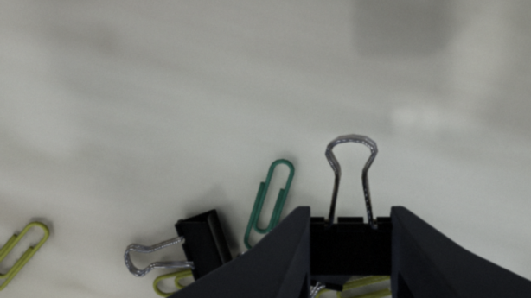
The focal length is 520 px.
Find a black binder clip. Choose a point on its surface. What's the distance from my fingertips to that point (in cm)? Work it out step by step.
Where the fingertips would meet: pixel (350, 231), depth: about 11.5 cm
Black binder clip: pixel (205, 236), depth: about 15.0 cm
Forward = object depth - fingertip depth = 15.0 - 11.5 = 3.5 cm
Right of the fingertips: about -4.1 cm
Down from the fingertips: about 1.2 cm
Straight-line distance = sqrt(forward^2 + right^2 + down^2) = sqrt(3.5^2 + (-4.1)^2 + 1.2^2) = 5.5 cm
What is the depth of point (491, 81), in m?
0.144
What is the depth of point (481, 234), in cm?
16.0
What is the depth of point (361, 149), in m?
0.151
